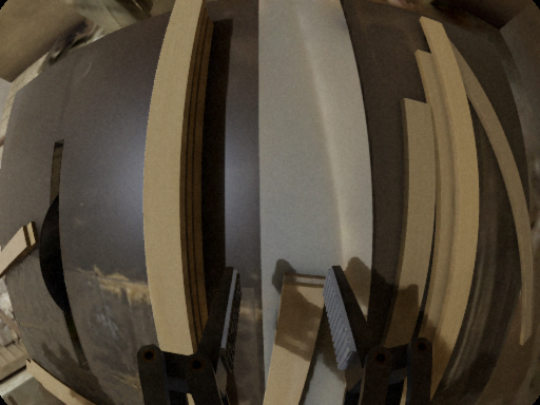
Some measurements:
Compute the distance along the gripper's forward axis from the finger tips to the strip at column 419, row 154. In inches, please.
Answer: Estimated 3.5 inches.
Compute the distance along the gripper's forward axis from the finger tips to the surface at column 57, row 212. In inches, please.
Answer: Estimated 3.8 inches.
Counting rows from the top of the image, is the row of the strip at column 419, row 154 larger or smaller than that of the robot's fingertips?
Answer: The row number is smaller for the strip at column 419, row 154.
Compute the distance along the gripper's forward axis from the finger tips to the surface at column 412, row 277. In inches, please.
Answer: Estimated 1.4 inches.
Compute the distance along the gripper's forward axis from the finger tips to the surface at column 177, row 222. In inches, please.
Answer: Estimated 1.5 inches.
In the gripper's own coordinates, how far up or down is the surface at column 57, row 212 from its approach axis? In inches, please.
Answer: The gripper should go 0.5 inches down.
